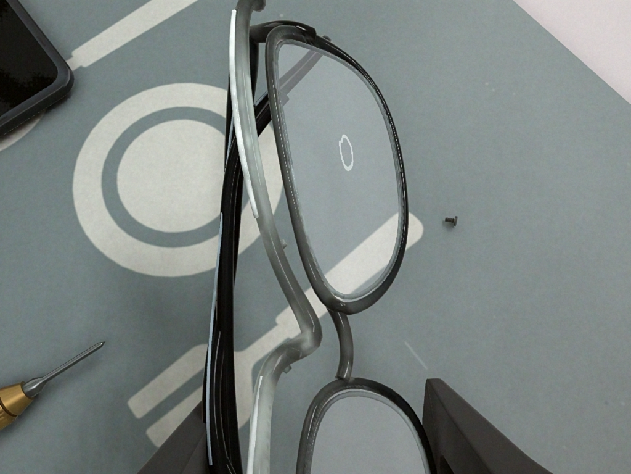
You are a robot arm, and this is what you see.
What is the distance between the surface at (137, 110) and the black framed glasses @ (327, 210), measured point to point?
(A) 84 centimetres (B) 44 centimetres (C) 12 centimetres (D) 23 centimetres
(C) 12 centimetres
Who is nearer to the camera, the gold precision screwdriver @ (12, 394) or the black framed glasses @ (327, 210)?
(A) the black framed glasses (B) the gold precision screwdriver
(A) the black framed glasses
Find the distance between the surface at (170, 52) and the camera.
(A) 20 centimetres (B) 7 centimetres (C) 4 centimetres (D) 12 centimetres
(A) 20 centimetres
what depth is the surface at (137, 110) at
(A) 183 centimetres (B) 86 centimetres (C) 41 centimetres (D) 19 centimetres
(D) 19 centimetres
what depth is the surface at (474, 233) at
(A) 29 centimetres (B) 7 centimetres (C) 18 centimetres (D) 11 centimetres
(C) 18 centimetres
Tell me the distance from the viewpoint to the surface at (623, 83).
(A) 20 centimetres (B) 10 centimetres (C) 5 centimetres
(A) 20 centimetres
In this image, is the surface at (493, 9) over 30 centimetres away from the camera?
(A) No (B) Yes
(A) No
